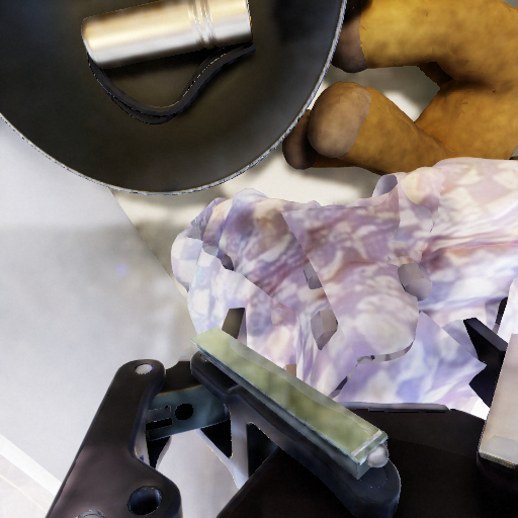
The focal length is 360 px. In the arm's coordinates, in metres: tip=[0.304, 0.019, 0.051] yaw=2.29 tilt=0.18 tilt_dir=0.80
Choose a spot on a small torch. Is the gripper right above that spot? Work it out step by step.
Small torch: at (130, 40)
Where the gripper would land: (320, 260)
Error right in the picture ≈ -0.102 m
Error up in the picture ≈ 0.121 m
Picture right, in the arm's axes = (cos(yaw), sin(yaw)) = (cos(2.29), sin(2.29)) = (-0.659, 0.752)
Picture up, in the arm's axes = (-sin(yaw), cos(yaw)) = (-0.752, -0.659)
Move = error right · picture right + error up · picture up = -0.102 · (-0.659, 0.752) + 0.121 · (-0.752, -0.659) = (-0.024, -0.156) m
Target = tip + move = (0.304, 0.019) + (-0.024, -0.156) = (0.280, -0.137) m
Distance to move = √((-0.024)² + (-0.156)²) = 0.158 m
Lined up (within 0.02 m)? 0.158 ≥ 0.02, so no
